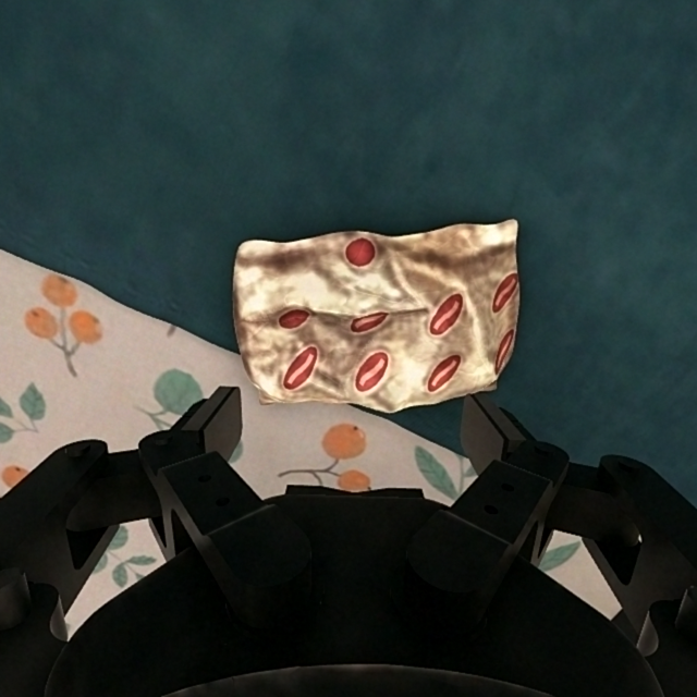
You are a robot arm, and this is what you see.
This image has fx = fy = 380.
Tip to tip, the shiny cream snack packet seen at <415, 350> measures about 15.4 centimeters.
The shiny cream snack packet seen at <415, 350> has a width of 9.4 centimeters.
